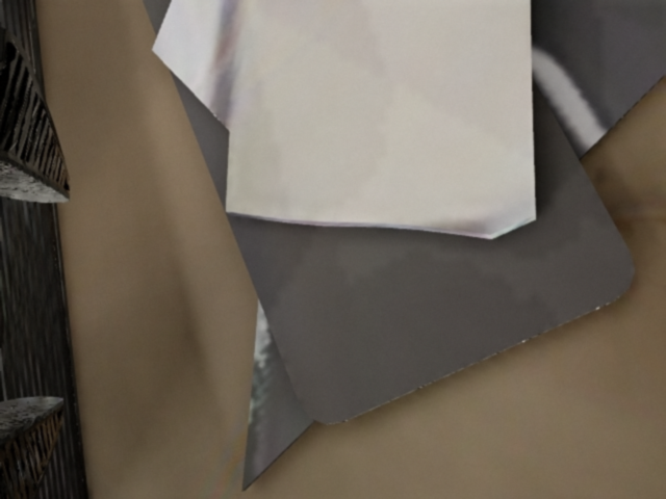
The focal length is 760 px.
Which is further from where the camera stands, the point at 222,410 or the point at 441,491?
the point at 222,410

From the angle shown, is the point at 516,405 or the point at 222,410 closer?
the point at 516,405

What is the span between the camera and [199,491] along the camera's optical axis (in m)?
0.260

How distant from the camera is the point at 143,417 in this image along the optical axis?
0.886ft

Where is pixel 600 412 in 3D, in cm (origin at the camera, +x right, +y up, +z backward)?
(8.3, -5.0, -23.5)

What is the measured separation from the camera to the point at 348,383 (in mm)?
246

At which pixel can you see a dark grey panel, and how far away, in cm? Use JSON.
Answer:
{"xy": [469, 300], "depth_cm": 24.1}

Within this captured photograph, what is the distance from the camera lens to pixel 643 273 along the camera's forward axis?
23.9 centimetres

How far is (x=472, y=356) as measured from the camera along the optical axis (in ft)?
0.779

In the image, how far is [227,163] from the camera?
10.77 inches

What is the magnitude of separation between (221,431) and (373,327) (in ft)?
0.214

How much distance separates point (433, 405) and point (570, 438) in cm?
4.3

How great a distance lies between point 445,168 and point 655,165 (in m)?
0.066

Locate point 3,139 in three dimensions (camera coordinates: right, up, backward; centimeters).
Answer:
(-6.5, 2.2, -15.0)

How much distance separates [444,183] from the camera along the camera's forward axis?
246 millimetres

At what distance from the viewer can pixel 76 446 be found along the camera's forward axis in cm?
26.8

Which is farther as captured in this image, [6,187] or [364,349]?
[364,349]

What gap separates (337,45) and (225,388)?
0.126 meters
